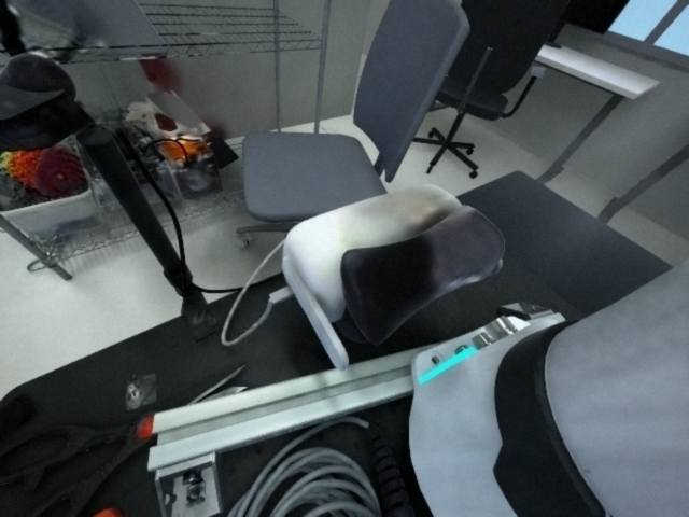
From the lens, point (530, 445) is about 5 inches away.
A string stretched from the office chair at pixel (398, 108) to the coiled grey cable at pixel (322, 461) would measure 34 inches.
The difference in camera distance, the office chair at pixel (398, 108) minus the coiled grey cable at pixel (322, 461), is 22 inches.
